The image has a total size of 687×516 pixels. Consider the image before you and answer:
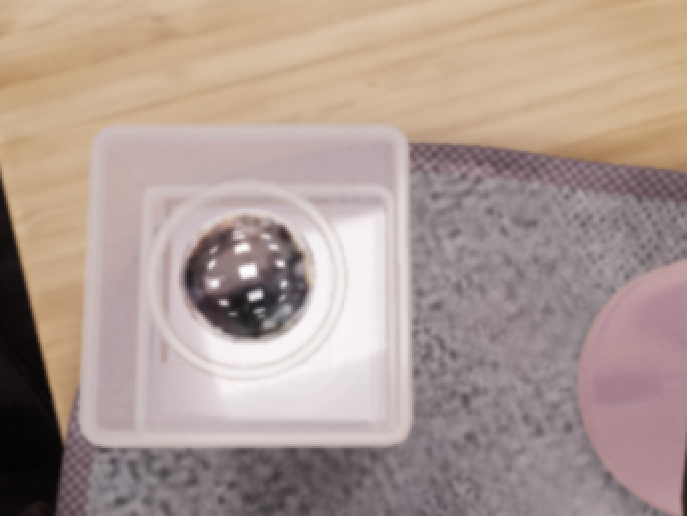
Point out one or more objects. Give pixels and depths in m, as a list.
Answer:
- clear rectangular container (229, 321): 0.124 m

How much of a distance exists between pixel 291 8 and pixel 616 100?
0.103 metres

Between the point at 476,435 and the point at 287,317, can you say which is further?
the point at 476,435

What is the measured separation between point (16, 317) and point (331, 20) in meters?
0.812

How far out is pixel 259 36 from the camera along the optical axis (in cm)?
30.1

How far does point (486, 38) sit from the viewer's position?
30.1 cm

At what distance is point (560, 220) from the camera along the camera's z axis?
0.285 meters

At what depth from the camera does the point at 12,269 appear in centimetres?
103.6

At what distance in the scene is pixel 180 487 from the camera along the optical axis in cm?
27.6

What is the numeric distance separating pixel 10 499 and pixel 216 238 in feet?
2.858

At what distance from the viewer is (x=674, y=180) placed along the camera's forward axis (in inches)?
11.21

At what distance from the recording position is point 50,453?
0.917 meters

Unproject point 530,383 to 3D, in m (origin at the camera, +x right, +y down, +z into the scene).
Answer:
(0.054, 0.036, 0.281)

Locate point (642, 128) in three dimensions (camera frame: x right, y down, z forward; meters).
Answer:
(0.091, -0.039, 0.297)

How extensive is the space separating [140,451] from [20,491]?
2.294 ft

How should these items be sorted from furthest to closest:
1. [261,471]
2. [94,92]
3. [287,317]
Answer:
[94,92] → [261,471] → [287,317]

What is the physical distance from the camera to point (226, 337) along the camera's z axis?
126mm
